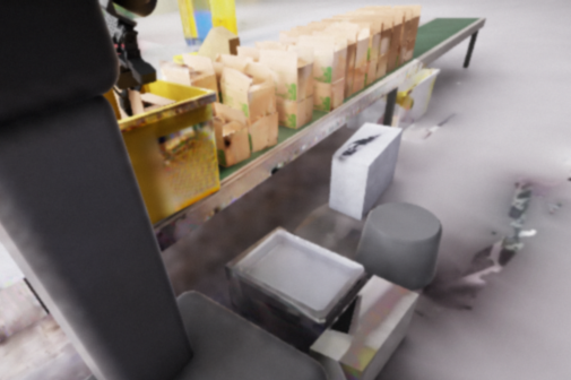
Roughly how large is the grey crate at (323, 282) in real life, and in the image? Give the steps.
Physical size ≈ 32.0 cm
Edges: (255, 247), (345, 297)
Apparent size = √((345 - 255)² + (297 - 247)²) = 103 px
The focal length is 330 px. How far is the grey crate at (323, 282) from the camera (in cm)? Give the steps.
Depth = focal length × physical size / apparent size = 330 × 32.0 / 103 = 102.5 cm
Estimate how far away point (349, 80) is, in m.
1.641
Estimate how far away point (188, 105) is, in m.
0.844
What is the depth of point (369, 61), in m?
1.740
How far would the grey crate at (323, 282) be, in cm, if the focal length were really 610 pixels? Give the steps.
Depth = focal length × physical size / apparent size = 610 × 32.0 / 103 = 189.5 cm
